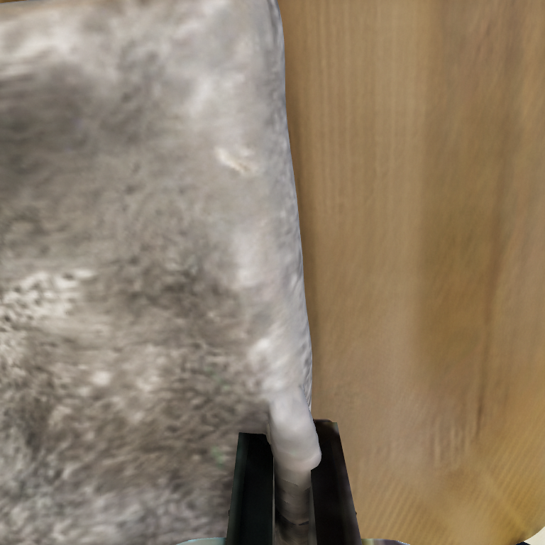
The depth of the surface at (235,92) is 7.4 centimeters.
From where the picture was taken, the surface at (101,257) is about 8.5 centimeters away.
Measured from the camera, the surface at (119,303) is 8.9 centimeters away.
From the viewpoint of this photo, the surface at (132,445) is 10.4 centimeters away.
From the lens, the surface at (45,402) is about 10.1 centimeters away.
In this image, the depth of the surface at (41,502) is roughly 10.3 centimeters.
